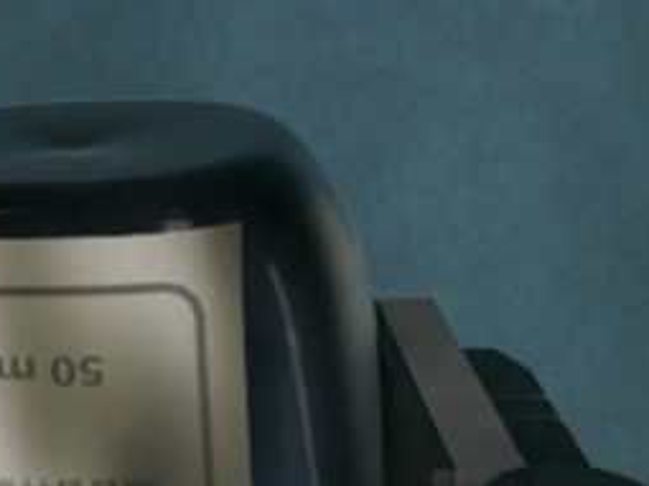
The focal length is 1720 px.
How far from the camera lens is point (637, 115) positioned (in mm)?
234

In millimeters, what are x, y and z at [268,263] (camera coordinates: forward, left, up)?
(133, 4, -2)

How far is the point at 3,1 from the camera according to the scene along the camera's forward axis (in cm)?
22.6

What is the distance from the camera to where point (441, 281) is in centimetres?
24.1

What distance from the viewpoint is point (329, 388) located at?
13.7cm

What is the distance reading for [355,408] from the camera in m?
0.140

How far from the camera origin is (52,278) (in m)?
0.130

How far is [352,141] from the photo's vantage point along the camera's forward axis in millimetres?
234

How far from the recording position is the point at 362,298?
0.467 ft

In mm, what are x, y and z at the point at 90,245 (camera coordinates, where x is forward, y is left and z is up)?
(129, 18, 0)

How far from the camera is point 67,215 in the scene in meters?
0.130
